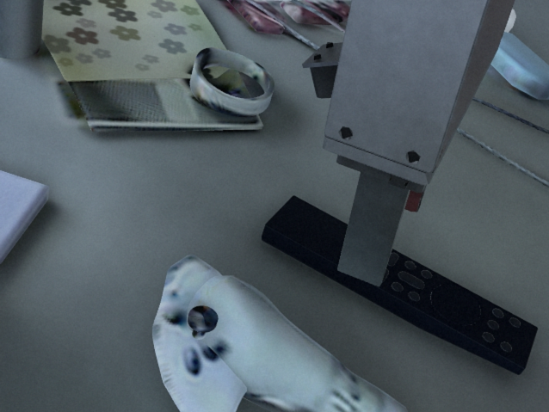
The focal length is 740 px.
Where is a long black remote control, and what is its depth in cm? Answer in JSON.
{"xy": [400, 281], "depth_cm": 43.0}
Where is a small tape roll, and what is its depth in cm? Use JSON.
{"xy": [201, 94], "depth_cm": 52.3}
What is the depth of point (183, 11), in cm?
61.8
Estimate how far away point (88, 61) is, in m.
0.522
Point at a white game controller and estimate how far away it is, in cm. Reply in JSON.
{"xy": [226, 359], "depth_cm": 33.3}
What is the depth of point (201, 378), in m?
0.327
